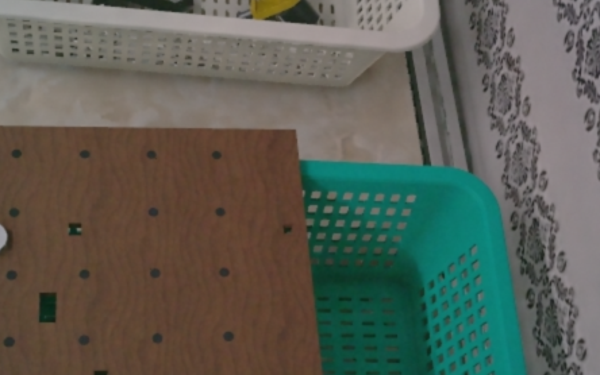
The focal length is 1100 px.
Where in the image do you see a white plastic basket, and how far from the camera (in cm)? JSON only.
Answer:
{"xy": [415, 31], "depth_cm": 76.5}

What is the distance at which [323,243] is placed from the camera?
745mm

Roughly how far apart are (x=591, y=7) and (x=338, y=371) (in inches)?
11.36

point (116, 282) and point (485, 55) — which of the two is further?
point (485, 55)

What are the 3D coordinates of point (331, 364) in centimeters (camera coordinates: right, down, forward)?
(2.1, 12.0, 74.3)

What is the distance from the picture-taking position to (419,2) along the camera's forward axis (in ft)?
2.56

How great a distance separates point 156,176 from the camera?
2.188 ft

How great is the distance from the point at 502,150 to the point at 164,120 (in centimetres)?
25.1

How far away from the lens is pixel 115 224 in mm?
646

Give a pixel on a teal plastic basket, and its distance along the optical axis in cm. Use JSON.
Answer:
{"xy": [464, 213], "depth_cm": 72.0}

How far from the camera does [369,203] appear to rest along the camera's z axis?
718mm

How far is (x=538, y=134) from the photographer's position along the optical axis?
742mm

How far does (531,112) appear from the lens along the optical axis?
2.472 ft

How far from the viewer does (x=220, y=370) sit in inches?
24.12

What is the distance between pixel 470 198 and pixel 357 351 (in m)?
0.13

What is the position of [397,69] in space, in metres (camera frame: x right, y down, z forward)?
(0.079, -0.095, 0.883)

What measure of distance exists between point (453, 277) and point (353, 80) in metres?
0.20

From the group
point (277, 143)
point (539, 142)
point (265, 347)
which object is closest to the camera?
point (265, 347)
